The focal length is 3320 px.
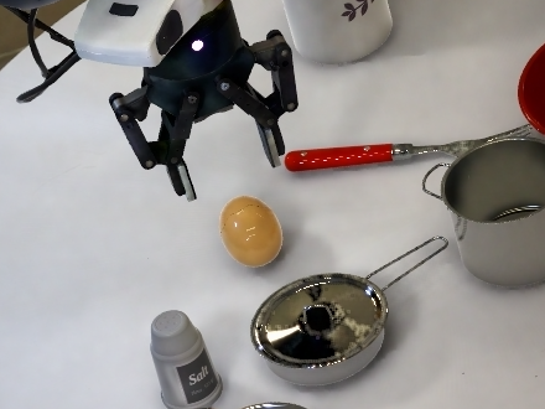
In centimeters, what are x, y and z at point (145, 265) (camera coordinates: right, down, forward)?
(-9.7, 4.7, 252.8)

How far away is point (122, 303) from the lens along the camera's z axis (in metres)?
2.501

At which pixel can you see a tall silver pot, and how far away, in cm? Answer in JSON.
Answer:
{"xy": [519, 176], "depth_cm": 245.6}

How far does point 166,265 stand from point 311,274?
0.119m

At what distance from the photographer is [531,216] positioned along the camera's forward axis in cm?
236.8

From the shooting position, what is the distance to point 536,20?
2646 millimetres

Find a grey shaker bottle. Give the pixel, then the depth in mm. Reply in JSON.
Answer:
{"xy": [187, 351], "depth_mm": 2360}

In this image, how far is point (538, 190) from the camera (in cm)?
246.0

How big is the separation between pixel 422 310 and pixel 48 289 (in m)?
0.304

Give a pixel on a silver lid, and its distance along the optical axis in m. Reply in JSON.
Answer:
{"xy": [326, 324], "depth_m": 2.385}

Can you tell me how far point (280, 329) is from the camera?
2.396 m

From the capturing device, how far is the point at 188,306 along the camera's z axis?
2480 mm

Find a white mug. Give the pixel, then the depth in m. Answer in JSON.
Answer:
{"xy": [340, 17], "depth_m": 2.630}

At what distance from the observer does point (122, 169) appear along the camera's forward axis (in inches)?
103.32

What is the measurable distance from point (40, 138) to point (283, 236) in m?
0.266

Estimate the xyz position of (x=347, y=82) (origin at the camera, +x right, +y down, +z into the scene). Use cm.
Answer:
(6.0, -9.7, 264.2)

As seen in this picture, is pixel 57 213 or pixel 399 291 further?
pixel 57 213

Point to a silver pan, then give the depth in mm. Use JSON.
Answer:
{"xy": [322, 377], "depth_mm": 2369}

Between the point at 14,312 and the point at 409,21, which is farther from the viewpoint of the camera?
the point at 409,21

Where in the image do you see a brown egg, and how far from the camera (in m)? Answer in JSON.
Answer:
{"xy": [231, 206], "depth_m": 2.490}

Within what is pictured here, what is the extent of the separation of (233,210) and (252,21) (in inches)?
11.52

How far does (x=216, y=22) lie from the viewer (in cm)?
234.2

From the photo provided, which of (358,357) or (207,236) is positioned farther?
(207,236)
